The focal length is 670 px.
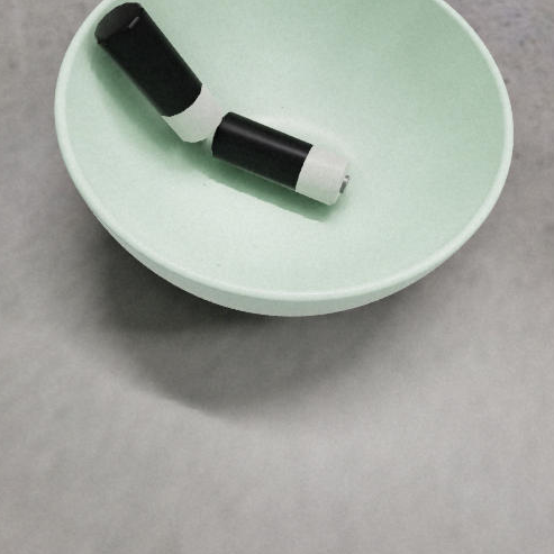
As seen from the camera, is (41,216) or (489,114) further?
(41,216)

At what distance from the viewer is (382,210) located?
22.1 cm

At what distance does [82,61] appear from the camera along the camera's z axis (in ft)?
0.624

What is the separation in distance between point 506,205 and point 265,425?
0.381 ft

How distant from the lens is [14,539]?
0.181m

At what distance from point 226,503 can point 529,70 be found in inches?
8.00

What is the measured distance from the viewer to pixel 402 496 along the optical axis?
18.9 centimetres

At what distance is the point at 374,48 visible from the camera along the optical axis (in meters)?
0.227

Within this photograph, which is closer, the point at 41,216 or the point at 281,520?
the point at 281,520

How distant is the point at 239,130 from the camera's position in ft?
0.704

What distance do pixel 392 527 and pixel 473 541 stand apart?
0.023 metres

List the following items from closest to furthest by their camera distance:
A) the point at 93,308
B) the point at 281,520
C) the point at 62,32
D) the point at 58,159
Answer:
1. the point at 281,520
2. the point at 93,308
3. the point at 58,159
4. the point at 62,32

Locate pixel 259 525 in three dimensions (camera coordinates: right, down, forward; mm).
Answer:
(-5, 67, 185)

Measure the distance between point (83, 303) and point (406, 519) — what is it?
114 mm

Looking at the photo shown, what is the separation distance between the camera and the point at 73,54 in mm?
186

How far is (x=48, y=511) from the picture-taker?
0.184 meters

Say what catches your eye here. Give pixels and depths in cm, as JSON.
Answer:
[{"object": "black cylinder", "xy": [126, 28], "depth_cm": 18.2}]

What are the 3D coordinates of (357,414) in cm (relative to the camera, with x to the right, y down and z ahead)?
(2.4, 4.1, 19.9)
